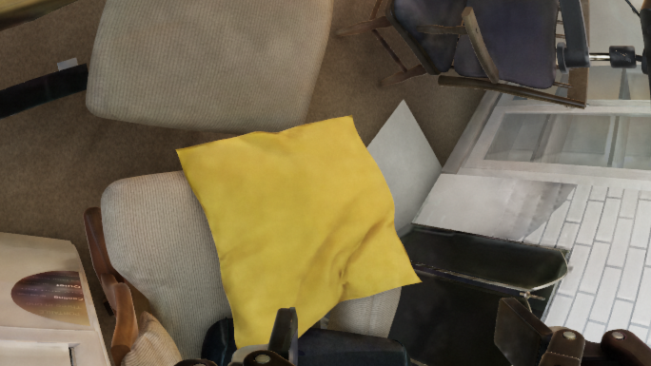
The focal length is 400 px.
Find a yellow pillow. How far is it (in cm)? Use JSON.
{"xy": [274, 208], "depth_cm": 68.7}
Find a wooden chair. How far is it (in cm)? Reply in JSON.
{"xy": [429, 21], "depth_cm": 118.3}
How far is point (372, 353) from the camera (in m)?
0.779
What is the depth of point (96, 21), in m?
0.903
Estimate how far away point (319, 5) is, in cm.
89.5
